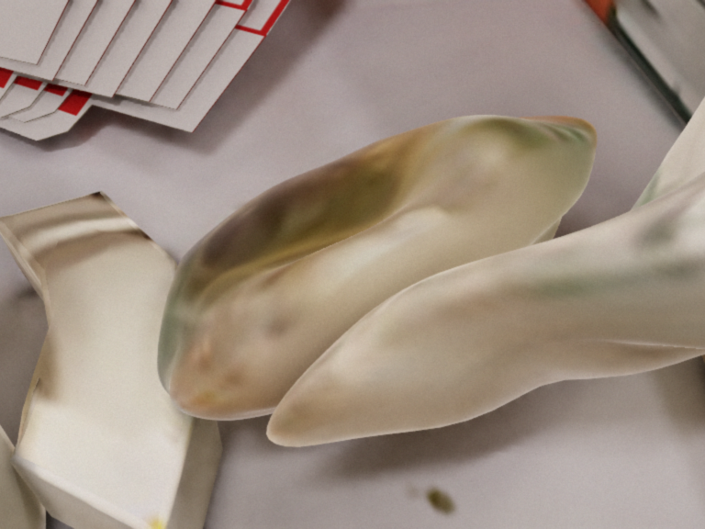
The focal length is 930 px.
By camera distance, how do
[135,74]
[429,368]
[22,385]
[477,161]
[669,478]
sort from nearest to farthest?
[429,368] < [477,161] < [669,478] < [22,385] < [135,74]

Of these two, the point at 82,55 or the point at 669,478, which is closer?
the point at 669,478

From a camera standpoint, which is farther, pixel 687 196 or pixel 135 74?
pixel 135 74

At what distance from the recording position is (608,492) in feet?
0.88

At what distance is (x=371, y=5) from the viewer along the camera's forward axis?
418 millimetres

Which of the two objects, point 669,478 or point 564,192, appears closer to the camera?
point 564,192

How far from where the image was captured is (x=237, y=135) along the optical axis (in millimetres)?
367

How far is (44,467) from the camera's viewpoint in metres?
0.24

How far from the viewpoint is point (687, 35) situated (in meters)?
0.34

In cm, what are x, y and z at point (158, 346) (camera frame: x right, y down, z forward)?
(-5.1, 2.2, 24.7)

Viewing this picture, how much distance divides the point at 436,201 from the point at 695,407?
0.14 m

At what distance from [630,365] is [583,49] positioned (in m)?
0.24

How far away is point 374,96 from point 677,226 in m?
0.24

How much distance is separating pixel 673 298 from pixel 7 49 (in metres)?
0.29

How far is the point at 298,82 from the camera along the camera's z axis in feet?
1.27

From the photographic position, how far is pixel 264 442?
282mm

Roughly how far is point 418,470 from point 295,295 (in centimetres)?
9.9

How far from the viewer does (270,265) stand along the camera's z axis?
22.2 centimetres

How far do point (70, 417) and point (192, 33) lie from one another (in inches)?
6.47

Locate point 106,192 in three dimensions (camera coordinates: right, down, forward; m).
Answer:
(-0.092, -0.027, 0.350)

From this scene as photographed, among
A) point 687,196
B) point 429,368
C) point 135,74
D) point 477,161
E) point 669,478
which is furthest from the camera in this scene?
point 135,74

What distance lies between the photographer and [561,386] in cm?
29.1

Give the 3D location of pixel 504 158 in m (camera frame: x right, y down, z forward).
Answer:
(0.035, -0.024, 0.211)
